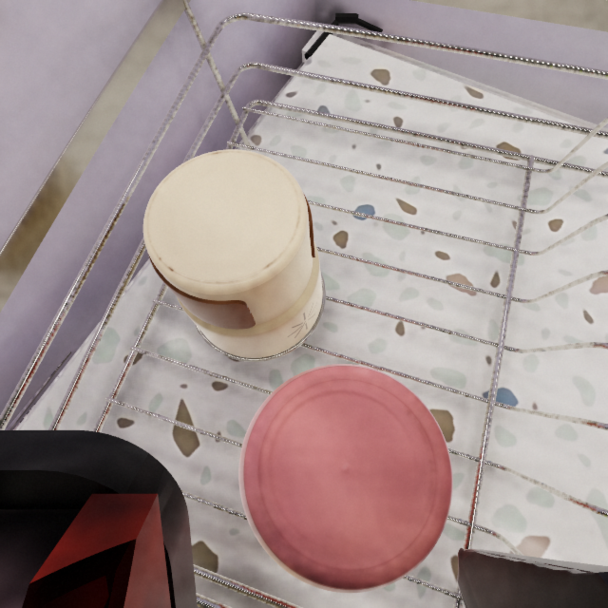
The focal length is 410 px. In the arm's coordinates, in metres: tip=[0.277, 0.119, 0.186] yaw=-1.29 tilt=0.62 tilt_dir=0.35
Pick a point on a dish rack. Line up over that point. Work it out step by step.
Dish rack: at (113, 89)
Going straight down, the gripper lands at: (316, 502)
Gap right in the image ≈ -0.087 m
Gap up in the image ≈ 0.177 m
Image right, in the arm's axes = (cos(yaw), sin(yaw)) = (cos(-1.29), sin(-1.29)) = (0.277, -0.961)
Image up, in the arm's axes = (-sin(yaw), cos(yaw)) = (0.961, 0.277)
Move = gap right × image right + gap up × image up = -0.087 × (0.277, -0.961) + 0.177 × (0.961, 0.277) = (0.146, 0.133) m
Target = tip + move = (0.277, 0.119) + (0.146, 0.133) = (0.423, 0.252) m
Length of the move = √(0.146² + 0.133²) = 0.197 m
Lined up before moving (within 0.02 m)? 0.197 ≥ 0.02, so no
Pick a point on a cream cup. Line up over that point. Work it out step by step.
Cream cup: at (257, 242)
Going straight down, the gripper lands at: (316, 502)
Gap right in the image ≈ -0.019 m
Gap up in the image ≈ 0.097 m
Image right, in the arm's axes = (cos(yaw), sin(yaw)) = (cos(-1.29), sin(-1.29)) = (0.277, -0.961)
Image up, in the arm's axes = (-sin(yaw), cos(yaw)) = (0.961, 0.277)
Move = gap right × image right + gap up × image up = -0.019 × (0.277, -0.961) + 0.097 × (0.961, 0.277) = (0.088, 0.045) m
Target = tip + move = (0.277, 0.119) + (0.088, 0.045) = (0.365, 0.164) m
Length of the move = √(0.088² + 0.045²) = 0.099 m
Lined up before moving (within 0.02 m)? 0.099 ≥ 0.02, so no
